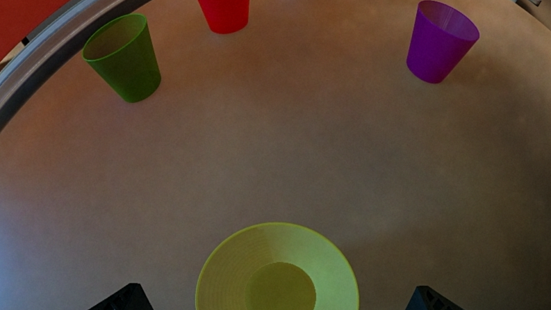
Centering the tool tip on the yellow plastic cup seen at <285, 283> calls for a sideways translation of 0.4 cm right.
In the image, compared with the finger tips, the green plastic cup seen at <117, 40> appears higher.
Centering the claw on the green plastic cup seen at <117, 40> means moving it 19.1 cm left and 11.8 cm up.
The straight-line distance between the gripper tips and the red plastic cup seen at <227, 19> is 30.7 cm.
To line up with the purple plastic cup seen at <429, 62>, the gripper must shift right.
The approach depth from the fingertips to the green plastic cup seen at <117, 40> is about 20.8 cm.
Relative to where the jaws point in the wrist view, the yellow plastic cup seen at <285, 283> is 7.2 cm down.
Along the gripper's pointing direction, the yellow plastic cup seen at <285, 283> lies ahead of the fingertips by 6.1 cm.
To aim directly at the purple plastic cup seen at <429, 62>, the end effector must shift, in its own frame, up.
